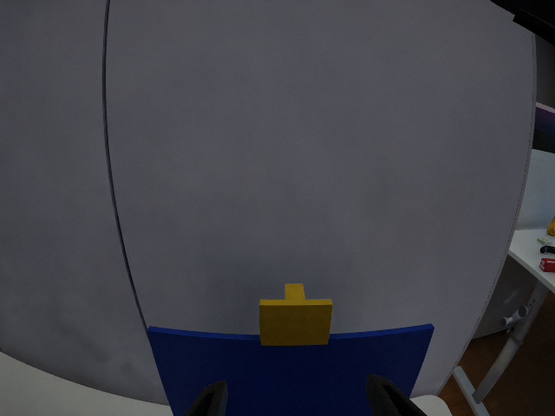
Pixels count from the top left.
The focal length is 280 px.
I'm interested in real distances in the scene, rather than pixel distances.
The distance from point 46,247 to point 450,346 is 50.5 cm.
When point 143,57 and point 511,140 are compared by camera distance, the farther is point 511,140.
Weighing point 474,84 against point 46,247 for camera distance, the nearer is point 474,84.
In camera coordinates, point 450,346 has a depth of 29.6 cm.
The scene depth at point 48,240 is 22.6 cm.
The distance from the camera to point 427,69 is 18.6 cm.
Going straight from point 143,57 to point 511,140 covers 33.9 cm.
